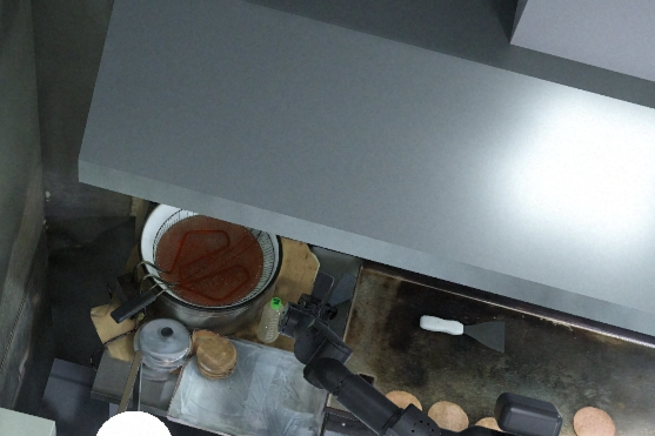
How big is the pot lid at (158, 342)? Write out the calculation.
Actual size ≈ 15.4 cm
Edges: (137, 342), (191, 342)
Size in the image = 191 - 137 = 54 px
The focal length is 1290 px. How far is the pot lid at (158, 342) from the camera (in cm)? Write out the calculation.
Distance = focal length · actual size / size in the image = 1290 · 15.4 / 54 = 367.9 cm
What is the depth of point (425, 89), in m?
2.620
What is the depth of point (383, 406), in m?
3.120
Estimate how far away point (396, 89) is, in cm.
262.5
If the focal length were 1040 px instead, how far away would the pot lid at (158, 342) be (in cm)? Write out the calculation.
Distance = focal length · actual size / size in the image = 1040 · 15.4 / 54 = 296.6 cm
